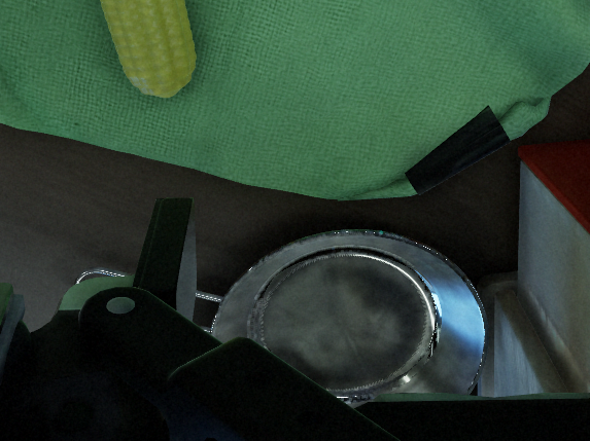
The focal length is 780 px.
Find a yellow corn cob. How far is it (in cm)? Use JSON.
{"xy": [147, 26], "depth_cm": 29.9}
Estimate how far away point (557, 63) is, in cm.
33.4
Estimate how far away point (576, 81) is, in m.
0.347
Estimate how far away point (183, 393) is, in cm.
9.2
